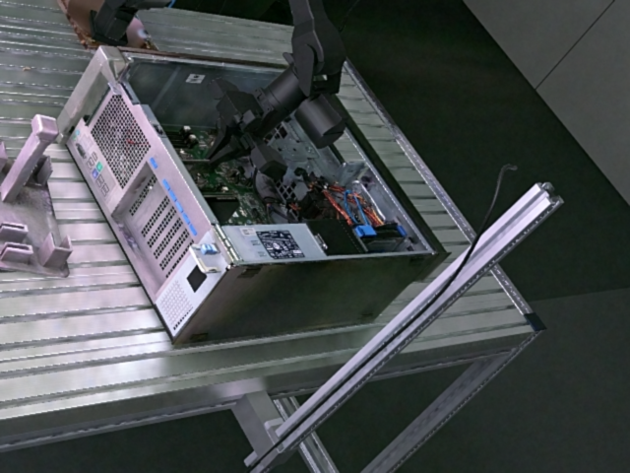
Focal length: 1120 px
- Camera-to-computer component at pixel (371, 234) range? (in cm) Digits only.
= 168
- Give me the depth of the spot at (339, 317). (in cm) Digits only.
= 174
- depth from camera for the spot at (71, 53)
(in cm) Digits only.
= 187
- What distance is the spot at (196, 115) from the camera at? (in cm) Digits only.
= 185
- Compute the depth of the spot at (361, 228) in camera coordinates. (in cm) Digits only.
= 167
